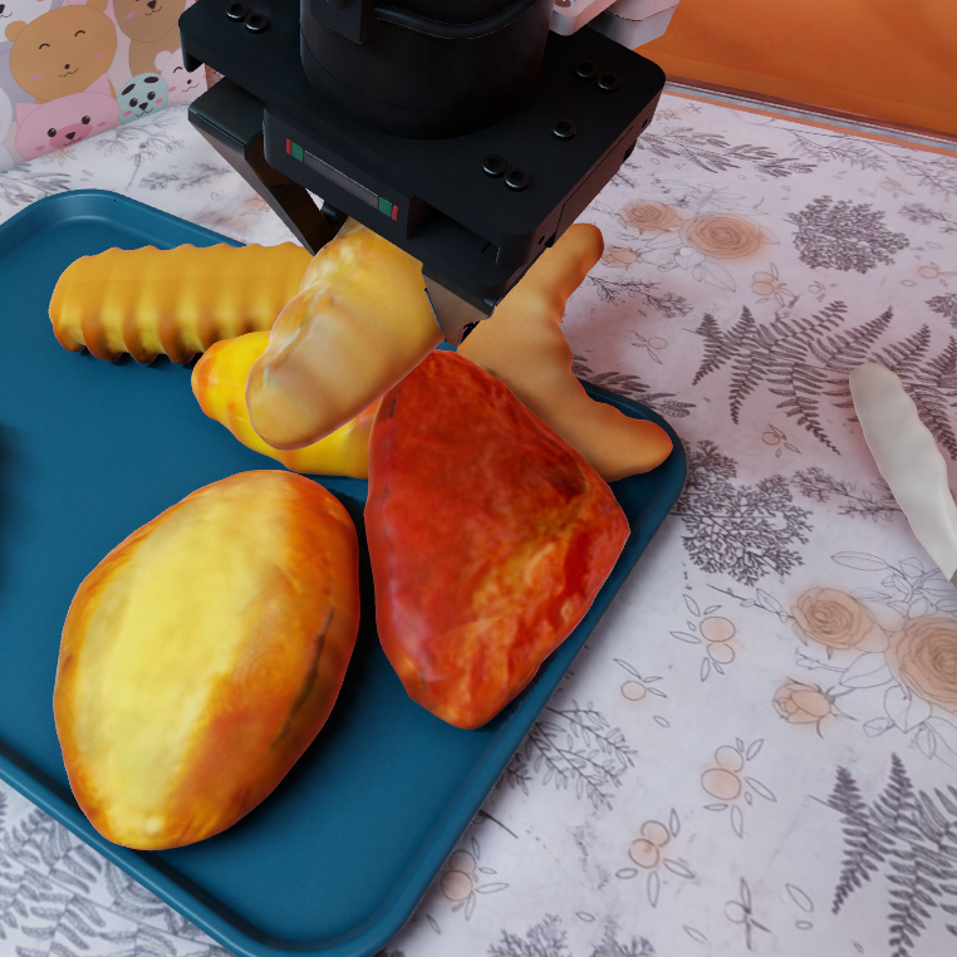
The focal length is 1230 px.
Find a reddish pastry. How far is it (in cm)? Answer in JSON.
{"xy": [465, 637], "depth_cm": 42.3}
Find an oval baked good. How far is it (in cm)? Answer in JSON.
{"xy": [151, 711], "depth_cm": 39.5}
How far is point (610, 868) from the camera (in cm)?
39.5
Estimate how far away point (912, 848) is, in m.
0.393
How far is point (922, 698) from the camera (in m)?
0.432
